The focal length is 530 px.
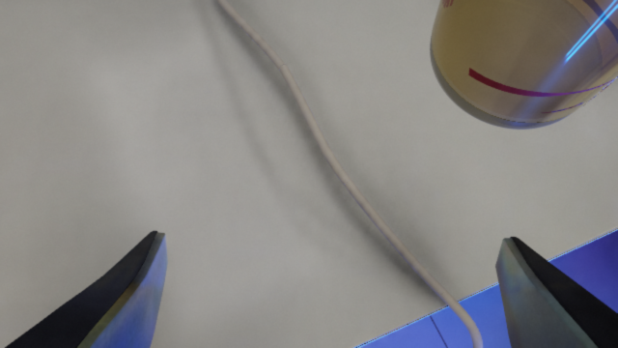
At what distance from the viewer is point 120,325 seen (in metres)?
0.088

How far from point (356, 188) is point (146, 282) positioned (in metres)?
0.102

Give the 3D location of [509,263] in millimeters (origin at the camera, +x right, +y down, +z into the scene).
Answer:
(40, 18, 106)

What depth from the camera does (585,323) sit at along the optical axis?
83mm

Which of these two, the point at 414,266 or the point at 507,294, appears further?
the point at 414,266

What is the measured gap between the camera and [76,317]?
0.085 m

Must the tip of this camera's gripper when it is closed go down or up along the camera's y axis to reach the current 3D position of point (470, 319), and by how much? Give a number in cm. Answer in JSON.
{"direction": "down", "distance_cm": 3.7}

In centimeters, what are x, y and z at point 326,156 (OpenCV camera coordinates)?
(0.6, -0.6, 18.8)

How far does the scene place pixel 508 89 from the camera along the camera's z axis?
186 millimetres

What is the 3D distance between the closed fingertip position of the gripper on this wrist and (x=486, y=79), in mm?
108

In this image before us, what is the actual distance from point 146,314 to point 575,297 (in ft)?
0.253

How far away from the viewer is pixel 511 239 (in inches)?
4.32

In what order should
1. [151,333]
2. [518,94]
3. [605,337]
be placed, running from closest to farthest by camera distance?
[605,337] → [151,333] → [518,94]

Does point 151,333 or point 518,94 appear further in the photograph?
point 518,94

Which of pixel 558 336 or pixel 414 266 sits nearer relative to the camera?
pixel 558 336

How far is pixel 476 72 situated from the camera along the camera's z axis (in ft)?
0.622

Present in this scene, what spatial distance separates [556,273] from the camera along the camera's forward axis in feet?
0.318

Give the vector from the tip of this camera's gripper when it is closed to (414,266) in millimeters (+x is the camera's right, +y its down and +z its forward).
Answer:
(34, 18, 74)

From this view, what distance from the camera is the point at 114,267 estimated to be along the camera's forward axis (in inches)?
3.85

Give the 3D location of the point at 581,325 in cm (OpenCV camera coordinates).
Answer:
(4.3, 2.4, 8.3)

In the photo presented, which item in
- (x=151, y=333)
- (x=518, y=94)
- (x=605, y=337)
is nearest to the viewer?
(x=605, y=337)

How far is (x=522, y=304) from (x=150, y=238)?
0.074m

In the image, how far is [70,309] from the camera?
0.283ft

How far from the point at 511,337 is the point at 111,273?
78 millimetres

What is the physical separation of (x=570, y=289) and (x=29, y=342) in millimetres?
89

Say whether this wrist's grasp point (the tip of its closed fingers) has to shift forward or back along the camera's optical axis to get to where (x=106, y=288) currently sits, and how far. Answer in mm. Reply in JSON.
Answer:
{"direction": "back", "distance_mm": 21}

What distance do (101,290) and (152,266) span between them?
0.011 m
